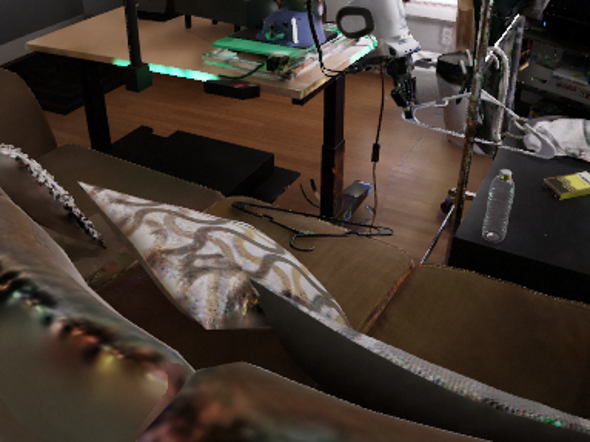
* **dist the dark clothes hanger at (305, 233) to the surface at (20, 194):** 66 cm
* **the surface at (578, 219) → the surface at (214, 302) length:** 109 cm
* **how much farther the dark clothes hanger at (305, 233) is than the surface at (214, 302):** 50 cm
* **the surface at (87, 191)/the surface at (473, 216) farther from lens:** The surface at (473, 216)
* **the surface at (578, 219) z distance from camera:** 151 cm
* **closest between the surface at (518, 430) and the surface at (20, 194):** The surface at (518, 430)
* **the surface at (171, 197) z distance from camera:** 162 cm
